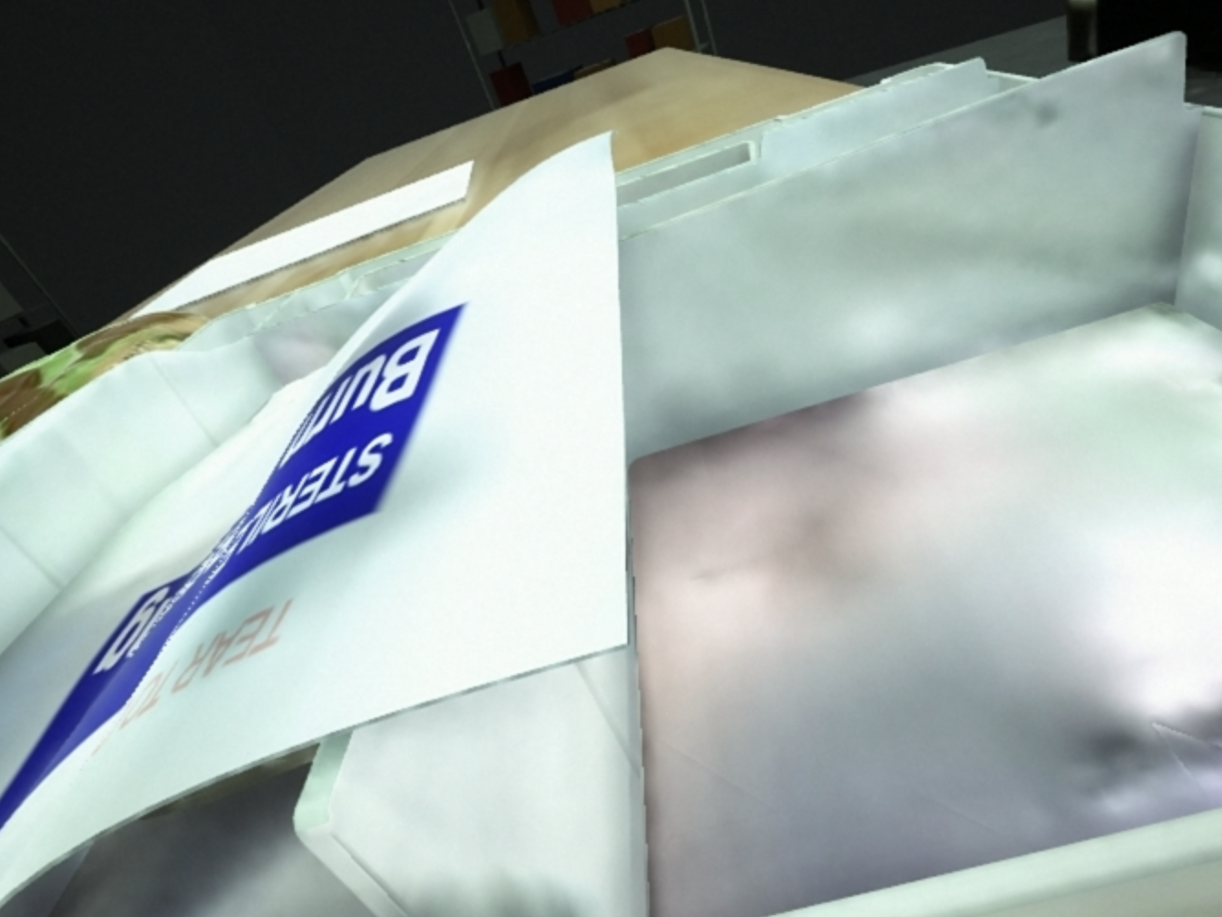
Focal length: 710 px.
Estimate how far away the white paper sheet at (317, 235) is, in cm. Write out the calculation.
Physical size ≈ 28.6 cm
Opposite edges: (155, 298), (469, 178)
Size in pixels = √((469 − 155)² + (298 − 178)²) = 336 px
Distance = focal length × physical size / size in pixels = 710 × 28.6 / 336 = 60.4 cm
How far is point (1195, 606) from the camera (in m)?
0.07
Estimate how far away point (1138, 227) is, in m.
0.12
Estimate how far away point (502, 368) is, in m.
0.06
